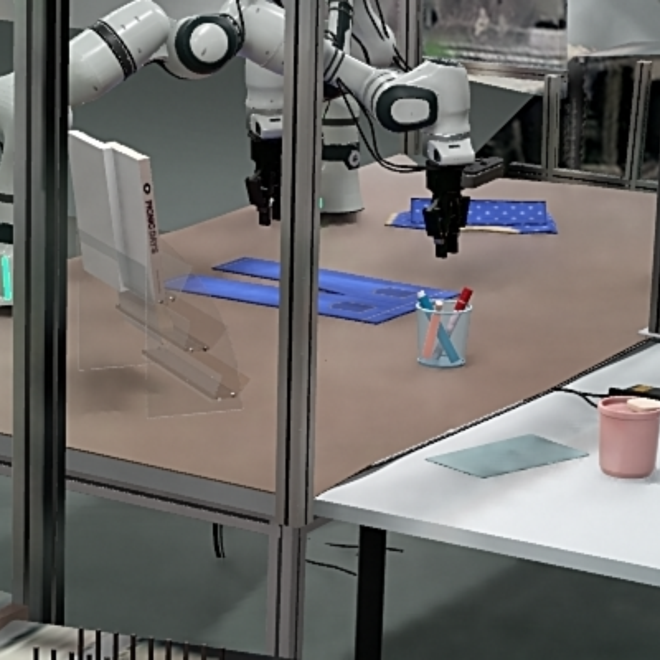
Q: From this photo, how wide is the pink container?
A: 9cm
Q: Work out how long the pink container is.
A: I'd put the pink container at 12cm.
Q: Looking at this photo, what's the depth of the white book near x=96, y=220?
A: I'd say 446cm.
